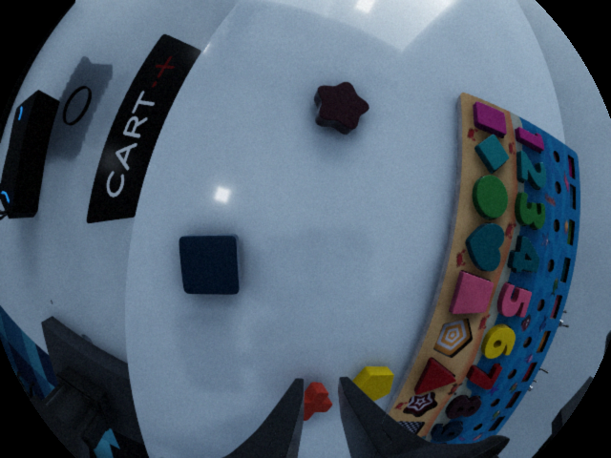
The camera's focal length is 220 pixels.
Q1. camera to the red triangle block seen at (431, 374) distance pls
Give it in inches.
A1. ~5.2 inches

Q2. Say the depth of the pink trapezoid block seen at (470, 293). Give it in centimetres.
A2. ~12.8 centimetres

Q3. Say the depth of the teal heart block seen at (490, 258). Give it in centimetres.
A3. ~12.5 centimetres

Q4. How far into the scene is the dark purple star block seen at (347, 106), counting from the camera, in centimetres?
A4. ~11.4 centimetres

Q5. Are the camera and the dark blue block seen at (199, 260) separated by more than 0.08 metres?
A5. yep

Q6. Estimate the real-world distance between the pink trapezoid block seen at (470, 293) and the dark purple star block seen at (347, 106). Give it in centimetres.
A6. ~15.3 centimetres

